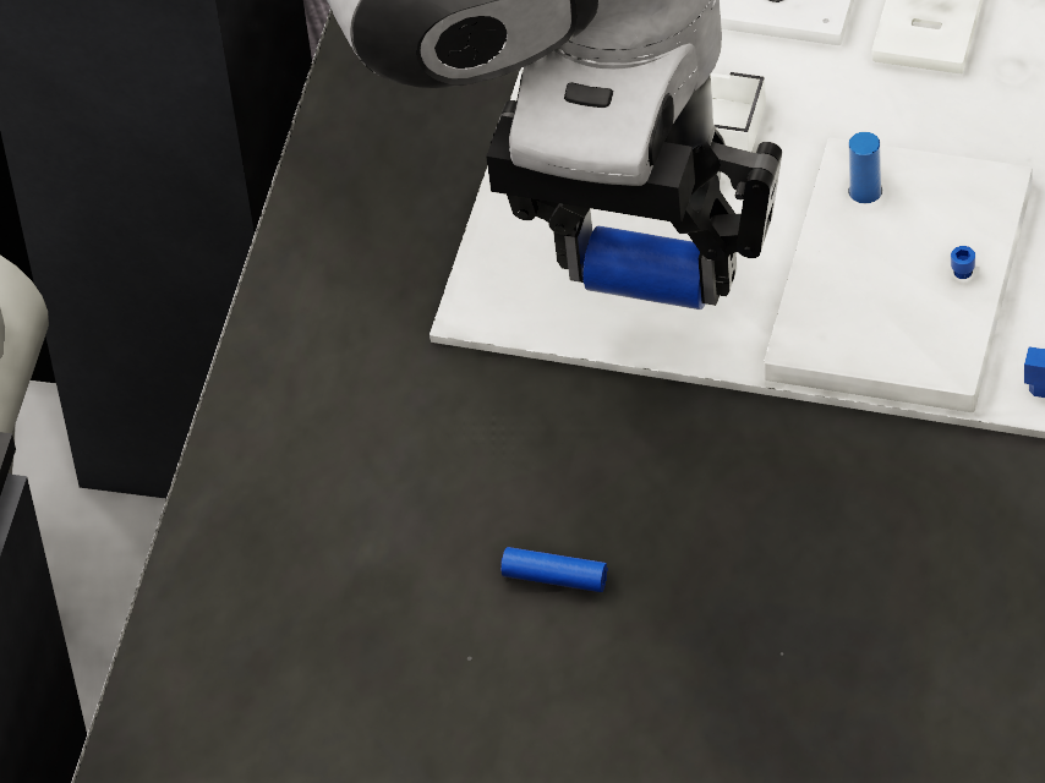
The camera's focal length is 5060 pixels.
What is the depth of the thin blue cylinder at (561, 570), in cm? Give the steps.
True size ≈ 5.0 cm
Edges: (501, 561), (606, 578)
Size in pixels = √((606 - 501)² + (578 - 561)²) = 106 px
Depth = focal length · true size / size in pixels = 5060 · 5.0 / 106 = 238.7 cm
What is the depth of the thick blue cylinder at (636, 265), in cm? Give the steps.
True size ≈ 5.7 cm
Edges: (585, 256), (699, 276)
Size in pixels = √((699 - 585)² + (276 - 256)²) = 116 px
Depth = focal length · true size / size in pixels = 5060 · 5.7 / 116 = 248.6 cm
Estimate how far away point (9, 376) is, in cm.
281.8
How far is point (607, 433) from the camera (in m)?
2.453
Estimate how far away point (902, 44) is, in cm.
258.2
